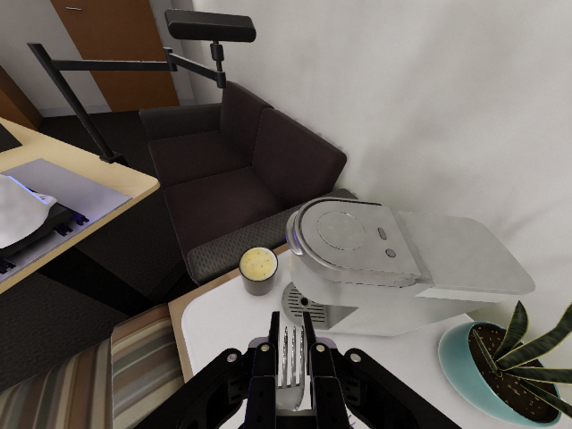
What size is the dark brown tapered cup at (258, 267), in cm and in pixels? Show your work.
True span ≈ 12.0 cm
Edge pixels: (258, 246), (258, 296)
Apparent span = 296 − 246 = 50 px
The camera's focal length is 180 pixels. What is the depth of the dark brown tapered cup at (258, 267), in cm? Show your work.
Distance = focal length × true span / apparent span = 180 × 12.0 / 50 = 43.2 cm
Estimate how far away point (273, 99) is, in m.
1.179
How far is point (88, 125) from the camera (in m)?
0.546
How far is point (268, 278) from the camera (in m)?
0.377
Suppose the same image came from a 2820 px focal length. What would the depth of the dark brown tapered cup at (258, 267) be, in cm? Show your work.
Distance = focal length × true span / apparent span = 2820 × 12.0 / 50 = 676.8 cm
